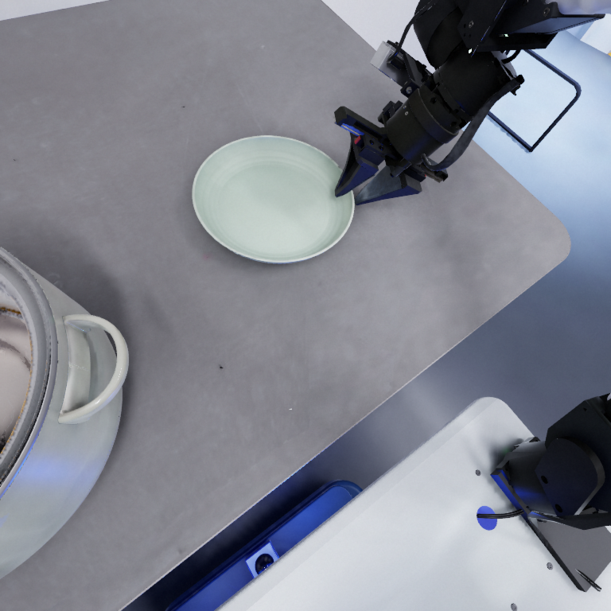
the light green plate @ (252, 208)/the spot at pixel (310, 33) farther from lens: The spot at pixel (310, 33)
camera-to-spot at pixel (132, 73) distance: 51.7 centimetres
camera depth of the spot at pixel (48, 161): 43.3 centimetres
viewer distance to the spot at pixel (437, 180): 42.3 centimetres
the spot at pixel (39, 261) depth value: 37.8 centimetres
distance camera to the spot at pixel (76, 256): 38.6 centimetres
